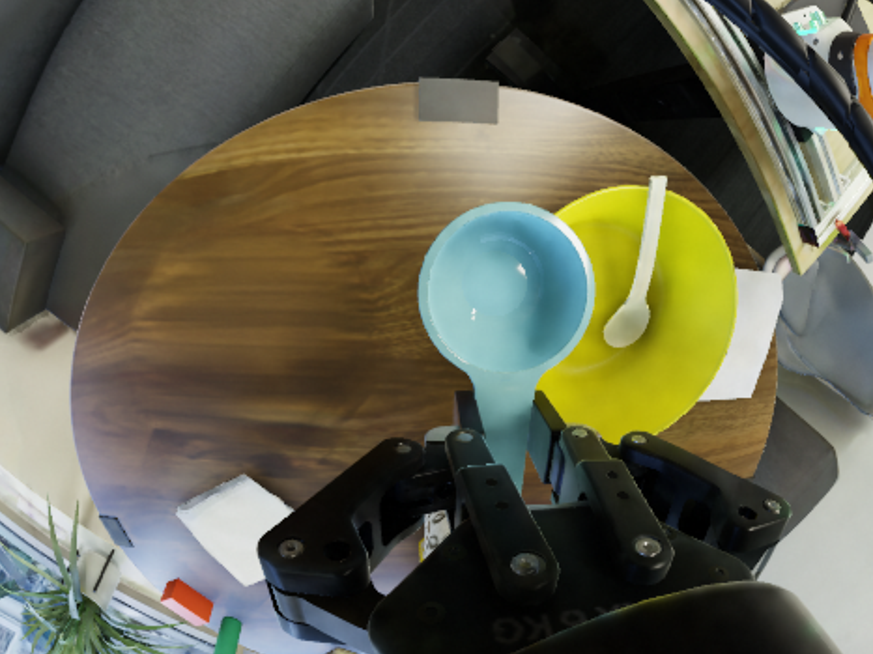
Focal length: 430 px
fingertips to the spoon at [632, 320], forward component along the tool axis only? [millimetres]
About 129 millimetres, forward only.
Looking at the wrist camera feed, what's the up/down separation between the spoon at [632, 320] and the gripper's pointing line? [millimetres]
9 millimetres up relative to the gripper axis.
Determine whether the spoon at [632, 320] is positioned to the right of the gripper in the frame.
yep
